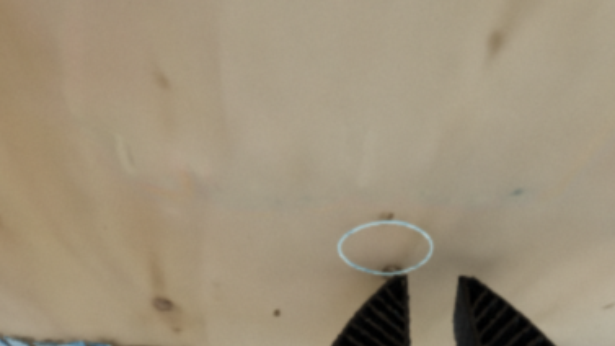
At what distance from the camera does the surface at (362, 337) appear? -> 9.6 centimetres
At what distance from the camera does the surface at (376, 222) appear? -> 11.2 centimetres
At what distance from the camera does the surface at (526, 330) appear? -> 8.6 centimetres
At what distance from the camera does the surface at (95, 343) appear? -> 20.6 centimetres
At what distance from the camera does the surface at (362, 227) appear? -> 11.5 centimetres
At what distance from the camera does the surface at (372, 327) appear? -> 9.8 centimetres
